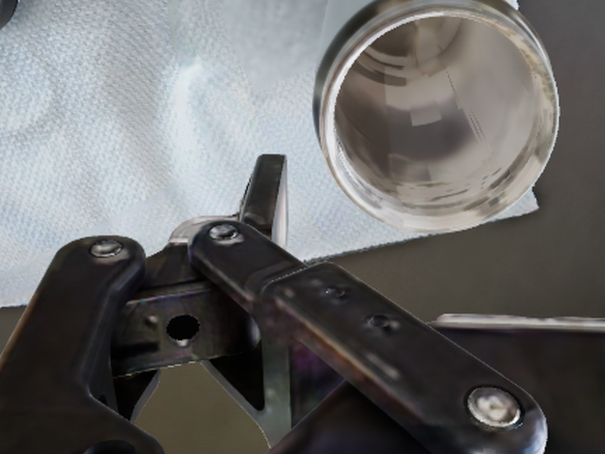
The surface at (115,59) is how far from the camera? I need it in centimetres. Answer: approx. 42 cm
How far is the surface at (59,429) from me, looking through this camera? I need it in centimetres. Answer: approx. 8 cm
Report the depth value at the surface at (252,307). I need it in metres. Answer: approx. 0.10 m
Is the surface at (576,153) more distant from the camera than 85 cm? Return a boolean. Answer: false
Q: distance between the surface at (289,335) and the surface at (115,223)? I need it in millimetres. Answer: approx. 406 mm
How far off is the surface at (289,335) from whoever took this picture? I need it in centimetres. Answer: approx. 9 cm
